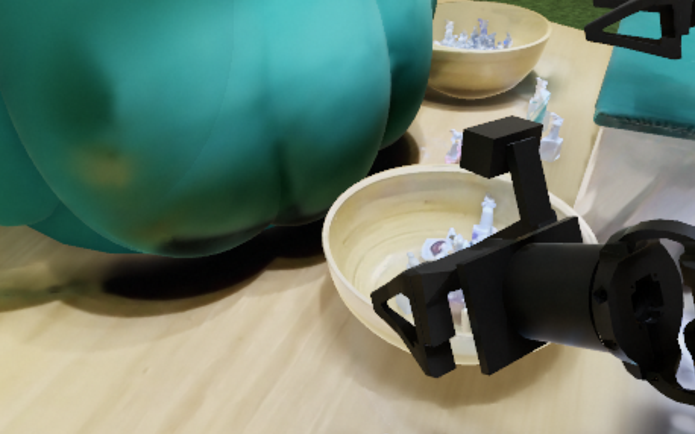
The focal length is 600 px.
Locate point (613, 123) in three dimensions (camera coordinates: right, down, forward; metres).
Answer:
(0.269, -0.096, 0.649)

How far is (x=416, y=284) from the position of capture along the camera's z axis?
352 mm

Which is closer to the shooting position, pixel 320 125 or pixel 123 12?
pixel 123 12

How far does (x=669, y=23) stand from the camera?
54.8cm

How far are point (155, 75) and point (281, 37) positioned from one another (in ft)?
0.456

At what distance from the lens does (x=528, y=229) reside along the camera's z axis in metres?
0.427

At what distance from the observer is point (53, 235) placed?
798mm

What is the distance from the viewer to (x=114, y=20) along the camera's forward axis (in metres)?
0.485

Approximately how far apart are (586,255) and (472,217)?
453 mm

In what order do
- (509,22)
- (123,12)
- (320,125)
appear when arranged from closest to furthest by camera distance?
(123,12) < (320,125) < (509,22)

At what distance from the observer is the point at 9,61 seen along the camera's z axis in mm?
515

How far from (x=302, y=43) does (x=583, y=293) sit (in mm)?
394

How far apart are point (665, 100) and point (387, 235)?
1.084 feet

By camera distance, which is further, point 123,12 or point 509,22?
point 509,22

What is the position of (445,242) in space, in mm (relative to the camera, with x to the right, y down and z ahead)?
(115, 30, 741)

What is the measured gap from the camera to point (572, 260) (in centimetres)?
33.0

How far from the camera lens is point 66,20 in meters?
0.479

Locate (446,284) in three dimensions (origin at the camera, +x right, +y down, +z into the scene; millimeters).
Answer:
(56, 39, 357)

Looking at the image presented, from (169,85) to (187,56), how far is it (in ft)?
0.102

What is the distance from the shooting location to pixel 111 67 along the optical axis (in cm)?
50.0

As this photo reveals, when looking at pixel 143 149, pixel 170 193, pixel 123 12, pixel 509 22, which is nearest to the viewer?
pixel 123 12

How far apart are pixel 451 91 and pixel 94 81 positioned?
0.730m

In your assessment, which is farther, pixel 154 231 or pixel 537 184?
pixel 154 231
